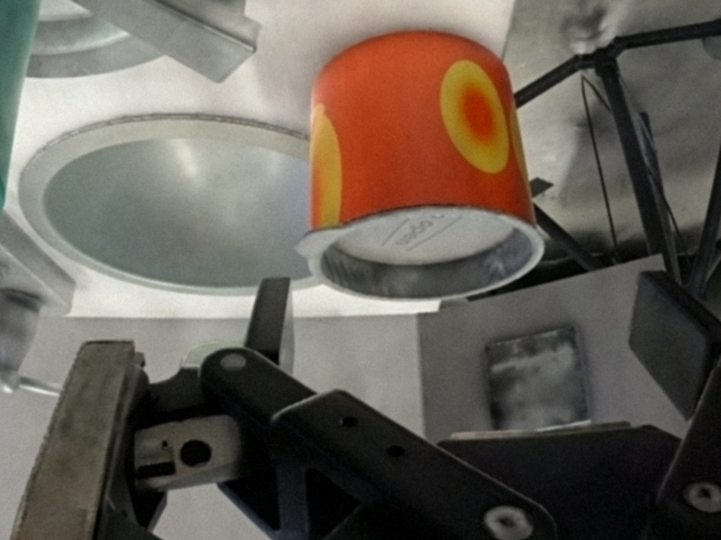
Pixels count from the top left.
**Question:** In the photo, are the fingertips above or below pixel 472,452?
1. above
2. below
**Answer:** 1

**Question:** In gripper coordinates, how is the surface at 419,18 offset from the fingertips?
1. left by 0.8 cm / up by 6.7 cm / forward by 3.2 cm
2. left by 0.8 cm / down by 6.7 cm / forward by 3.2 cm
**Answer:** 1

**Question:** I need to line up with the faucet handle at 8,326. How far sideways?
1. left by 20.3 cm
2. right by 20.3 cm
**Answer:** 1

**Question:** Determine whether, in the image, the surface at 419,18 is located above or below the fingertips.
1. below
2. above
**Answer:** 2

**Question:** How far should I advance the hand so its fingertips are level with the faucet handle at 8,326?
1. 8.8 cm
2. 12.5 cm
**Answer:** 2

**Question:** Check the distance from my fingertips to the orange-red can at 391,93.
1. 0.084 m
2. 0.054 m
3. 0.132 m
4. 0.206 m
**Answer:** 2

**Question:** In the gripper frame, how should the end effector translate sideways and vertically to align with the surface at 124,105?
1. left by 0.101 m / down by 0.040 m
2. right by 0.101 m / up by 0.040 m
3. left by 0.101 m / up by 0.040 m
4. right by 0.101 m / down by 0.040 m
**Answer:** 3

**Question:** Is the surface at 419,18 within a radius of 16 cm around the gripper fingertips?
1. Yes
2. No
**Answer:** 1

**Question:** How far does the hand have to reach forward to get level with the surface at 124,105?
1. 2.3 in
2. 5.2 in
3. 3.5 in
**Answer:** 1

